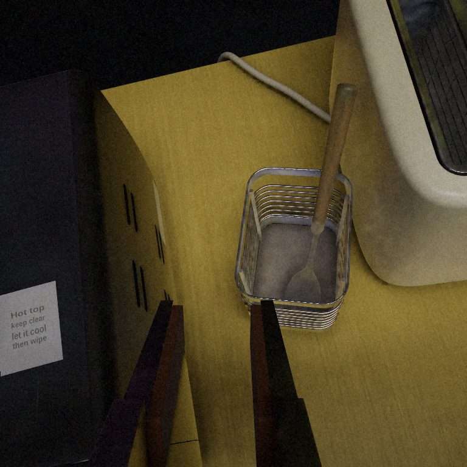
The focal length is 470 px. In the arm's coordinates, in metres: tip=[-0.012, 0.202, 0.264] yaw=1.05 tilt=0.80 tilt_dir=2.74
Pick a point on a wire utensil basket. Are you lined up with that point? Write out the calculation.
Wire utensil basket: pixel (284, 258)
Where the gripper would land if it went straight down: (267, 391)
Gap right in the picture ≈ 0.019 m
Gap up in the picture ≈ 0.110 m
Picture right, in the arm's axes = (cos(yaw), sin(yaw)) = (cos(1.05), sin(1.05)) = (0.498, 0.867)
Picture up, in the arm's axes = (-sin(yaw), cos(yaw)) = (-0.867, 0.498)
Move = gap right × picture right + gap up × picture up = 0.019 × (0.498, 0.867) + 0.110 × (-0.867, 0.498) = (-0.086, 0.071) m
Target = tip + move = (-0.012, 0.202) + (-0.086, 0.071) = (-0.098, 0.273) m
Length of the move = √((-0.086)² + 0.071²) = 0.112 m
Lined up (within 0.02 m)? 0.112 ≥ 0.02, so no
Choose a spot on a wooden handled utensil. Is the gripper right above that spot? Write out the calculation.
Wooden handled utensil: pixel (295, 289)
Where the gripper would land if it went straight down: (267, 391)
Gap right in the picture ≈ 0.027 m
Gap up in the picture ≈ 0.076 m
Picture right, in the arm's axes = (cos(yaw), sin(yaw)) = (cos(1.05), sin(1.05)) = (0.498, 0.867)
Picture up, in the arm's axes = (-sin(yaw), cos(yaw)) = (-0.867, 0.498)
Move = gap right × picture right + gap up × picture up = 0.027 × (0.498, 0.867) + 0.076 × (-0.867, 0.498) = (-0.052, 0.061) m
Target = tip + move = (-0.012, 0.202) + (-0.052, 0.061) = (-0.064, 0.263) m
Length of the move = √((-0.052)² + 0.061²) = 0.080 m
Lined up (within 0.02 m)? 0.080 ≥ 0.02, so no
